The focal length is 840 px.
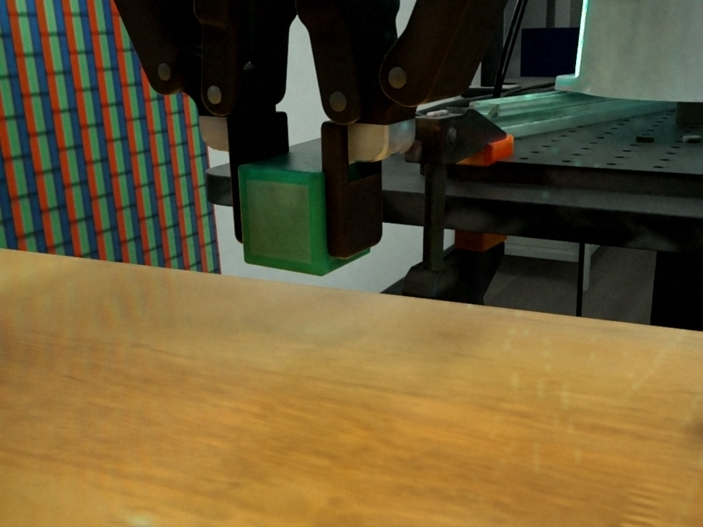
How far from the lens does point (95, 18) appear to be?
1.038 m

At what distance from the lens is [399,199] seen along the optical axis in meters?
0.477

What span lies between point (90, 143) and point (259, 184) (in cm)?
87.3

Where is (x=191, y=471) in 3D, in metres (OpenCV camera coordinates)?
(-0.034, 0.044, 0.179)

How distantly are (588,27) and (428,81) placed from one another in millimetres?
432

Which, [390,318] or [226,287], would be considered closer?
[390,318]

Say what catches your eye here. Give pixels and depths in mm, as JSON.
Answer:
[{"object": "green block", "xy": [287, 237], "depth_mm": 234}]

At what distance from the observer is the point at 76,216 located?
103.0 centimetres

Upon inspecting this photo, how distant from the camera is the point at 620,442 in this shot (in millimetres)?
187

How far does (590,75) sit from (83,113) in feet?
2.204

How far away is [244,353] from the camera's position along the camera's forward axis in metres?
0.242

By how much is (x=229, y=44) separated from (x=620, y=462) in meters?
0.145

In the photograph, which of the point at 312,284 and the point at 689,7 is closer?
the point at 689,7

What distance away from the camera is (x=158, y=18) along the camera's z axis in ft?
0.793

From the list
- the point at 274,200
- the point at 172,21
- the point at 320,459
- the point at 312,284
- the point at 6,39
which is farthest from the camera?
the point at 312,284

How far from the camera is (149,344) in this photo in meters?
0.250

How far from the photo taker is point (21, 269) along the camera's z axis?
1.089ft

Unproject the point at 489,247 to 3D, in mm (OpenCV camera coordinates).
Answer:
(84, -10, 509)
